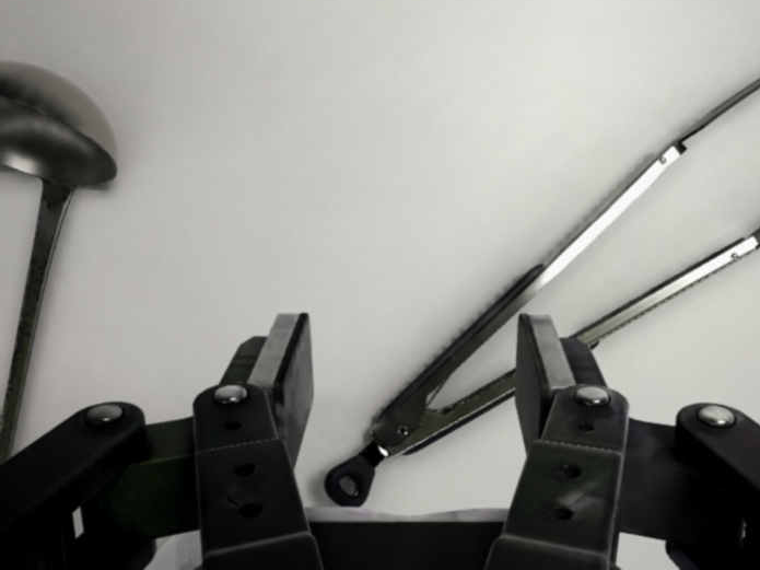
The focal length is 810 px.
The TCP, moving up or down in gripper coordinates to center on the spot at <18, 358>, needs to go 0.107 m down.
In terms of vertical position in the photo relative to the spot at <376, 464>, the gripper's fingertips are further up.
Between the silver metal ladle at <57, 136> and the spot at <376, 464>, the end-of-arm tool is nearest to the spot at <376, 464>.
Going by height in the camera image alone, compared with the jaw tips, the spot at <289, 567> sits lower.
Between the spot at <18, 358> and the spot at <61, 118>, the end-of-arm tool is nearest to the spot at <61, 118>.
